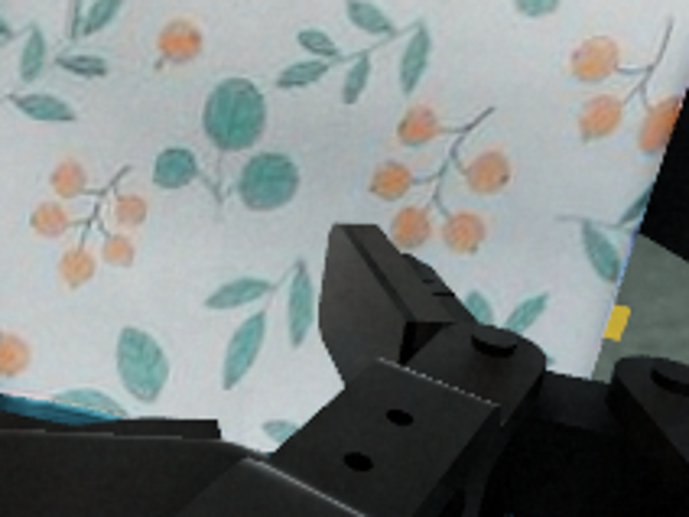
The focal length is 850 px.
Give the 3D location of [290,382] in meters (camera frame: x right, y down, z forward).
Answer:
(-0.033, 0.066, 0.479)

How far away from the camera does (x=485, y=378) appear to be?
0.352 ft

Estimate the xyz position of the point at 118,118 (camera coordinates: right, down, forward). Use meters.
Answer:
(-0.111, -0.069, 0.406)

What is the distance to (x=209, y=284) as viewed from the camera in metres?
0.448

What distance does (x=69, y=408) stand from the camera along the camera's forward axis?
458mm

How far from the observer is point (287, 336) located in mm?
469

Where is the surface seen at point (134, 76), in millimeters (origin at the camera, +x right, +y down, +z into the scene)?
(-101, -88, 400)

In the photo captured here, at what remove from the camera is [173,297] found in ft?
1.466

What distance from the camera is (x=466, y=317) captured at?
13.3cm

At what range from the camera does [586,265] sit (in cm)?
48.9

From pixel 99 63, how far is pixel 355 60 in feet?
0.407

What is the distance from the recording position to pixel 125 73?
398 millimetres

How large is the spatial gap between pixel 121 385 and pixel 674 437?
390 millimetres

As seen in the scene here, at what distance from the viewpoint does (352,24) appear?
1.366 ft
